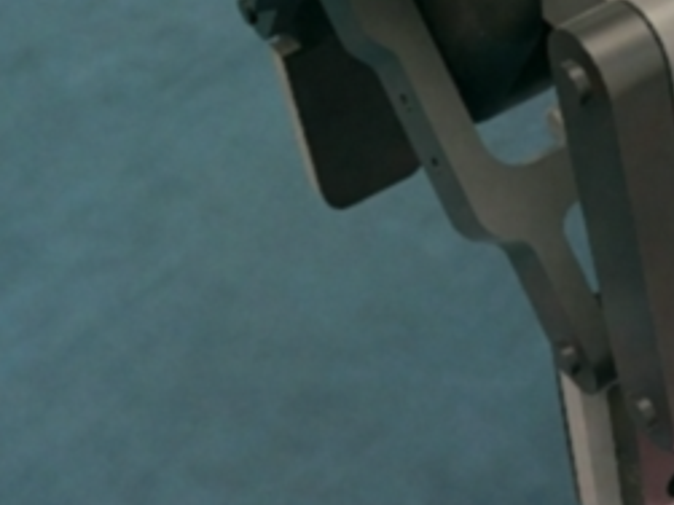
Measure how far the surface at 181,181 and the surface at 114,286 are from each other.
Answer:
A string stretched from the surface at 181,181 to the surface at 114,286 would measure 0.045 meters.
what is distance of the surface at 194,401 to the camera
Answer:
The camera is separated from the surface at 194,401 by 0.434 meters.
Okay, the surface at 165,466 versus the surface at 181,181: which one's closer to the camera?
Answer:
The surface at 165,466 and the surface at 181,181 differ in depth, and the closer of them is the surface at 165,466.
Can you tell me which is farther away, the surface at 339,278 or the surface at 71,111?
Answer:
Seen from the camera, of the surface at 339,278 and the surface at 71,111 the further one is the surface at 71,111.
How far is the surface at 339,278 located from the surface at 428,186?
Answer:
As the crow flies, the surface at 339,278 to the surface at 428,186 is 0.042 meters.
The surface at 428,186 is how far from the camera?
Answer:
In this image, the depth of the surface at 428,186 is roughly 0.475 meters.
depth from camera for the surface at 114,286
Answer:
Looking through the camera, the surface at 114,286 is about 0.473 meters away.
